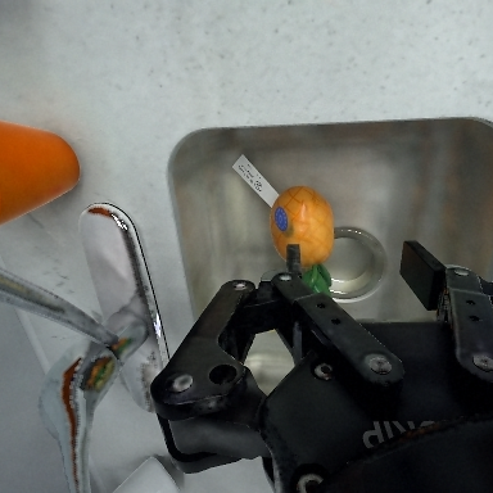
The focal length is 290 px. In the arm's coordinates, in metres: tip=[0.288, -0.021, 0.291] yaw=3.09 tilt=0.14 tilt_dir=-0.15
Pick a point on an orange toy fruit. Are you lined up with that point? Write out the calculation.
Orange toy fruit: pixel (293, 215)
Going straight down, the gripper lands at: (338, 186)
Offset right in the image ≈ -0.049 m
Offset up in the image ≈ -0.017 m
Image right, in the arm's axes = (cos(yaw), sin(yaw)) = (cos(3.09), sin(3.09)) = (-0.999, 0.052)
Image up, in the arm's axes = (-sin(yaw), cos(yaw)) = (-0.052, -0.999)
Move = offset right * image right + offset up * image up = -0.049 * (-0.999, 0.052) + (-0.017) * (-0.052, -0.999) = (0.050, 0.014) m
New position = tip + move = (0.288, -0.021) + (0.050, 0.014) = (0.338, -0.007) m
Distance to move = sqrt(0.050^2 + 0.014^2) = 0.052 m
Lined up (within 0.02 m)? 0.052 >= 0.02, so no
